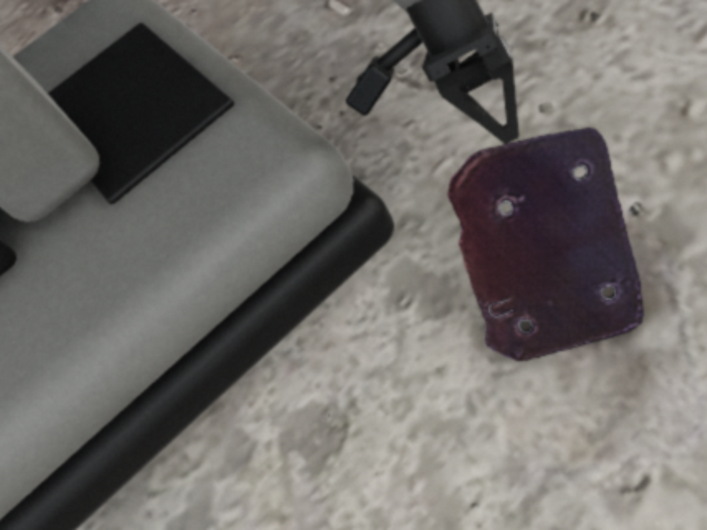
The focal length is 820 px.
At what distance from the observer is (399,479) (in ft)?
2.522

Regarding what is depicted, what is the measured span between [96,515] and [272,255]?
0.334m

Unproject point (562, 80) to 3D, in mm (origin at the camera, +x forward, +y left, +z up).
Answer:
(936, -246, 218)

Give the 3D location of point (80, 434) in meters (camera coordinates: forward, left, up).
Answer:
(0.728, 0.227, -0.141)

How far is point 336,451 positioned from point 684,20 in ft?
2.056

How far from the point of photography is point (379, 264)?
2.937 ft

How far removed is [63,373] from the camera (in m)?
0.707

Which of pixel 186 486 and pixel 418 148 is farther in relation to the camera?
pixel 418 148

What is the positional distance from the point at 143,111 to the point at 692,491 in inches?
24.23

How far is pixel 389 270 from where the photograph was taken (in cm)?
88.7

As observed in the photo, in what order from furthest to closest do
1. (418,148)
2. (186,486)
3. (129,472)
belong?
(418,148) > (186,486) > (129,472)

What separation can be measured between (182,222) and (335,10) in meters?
0.523

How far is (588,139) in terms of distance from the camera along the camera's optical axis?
70.2 centimetres

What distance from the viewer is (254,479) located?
0.821 m

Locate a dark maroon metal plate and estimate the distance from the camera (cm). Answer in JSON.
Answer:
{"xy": [509, 269], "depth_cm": 75.2}

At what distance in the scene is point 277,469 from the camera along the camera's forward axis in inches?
32.19

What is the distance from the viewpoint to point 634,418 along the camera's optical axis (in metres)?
0.718

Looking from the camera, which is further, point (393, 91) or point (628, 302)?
point (393, 91)
